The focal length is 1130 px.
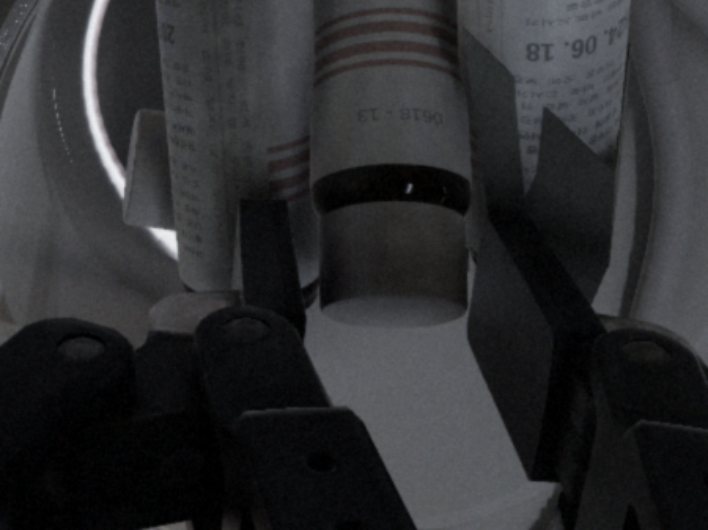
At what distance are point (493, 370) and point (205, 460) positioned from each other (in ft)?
0.180

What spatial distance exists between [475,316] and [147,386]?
67 millimetres

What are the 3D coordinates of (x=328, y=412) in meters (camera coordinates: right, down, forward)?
(-0.003, 0.014, 0.108)

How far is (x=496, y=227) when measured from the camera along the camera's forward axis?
0.169m

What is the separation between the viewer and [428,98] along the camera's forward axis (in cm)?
16.3

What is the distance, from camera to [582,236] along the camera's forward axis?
6.96 inches

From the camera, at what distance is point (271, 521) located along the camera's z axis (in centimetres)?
9.4

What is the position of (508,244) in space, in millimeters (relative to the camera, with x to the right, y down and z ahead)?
(22, -3, 164)

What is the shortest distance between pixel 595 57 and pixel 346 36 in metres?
0.035

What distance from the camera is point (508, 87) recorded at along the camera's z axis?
0.529 ft

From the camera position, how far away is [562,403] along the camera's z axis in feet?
0.476

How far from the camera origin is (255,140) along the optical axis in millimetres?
166

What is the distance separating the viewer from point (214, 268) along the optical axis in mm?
175

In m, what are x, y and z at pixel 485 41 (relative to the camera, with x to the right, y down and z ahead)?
(0.018, -0.031, 0.159)

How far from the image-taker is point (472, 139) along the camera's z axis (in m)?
0.174

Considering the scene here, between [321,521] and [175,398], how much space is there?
0.113 ft
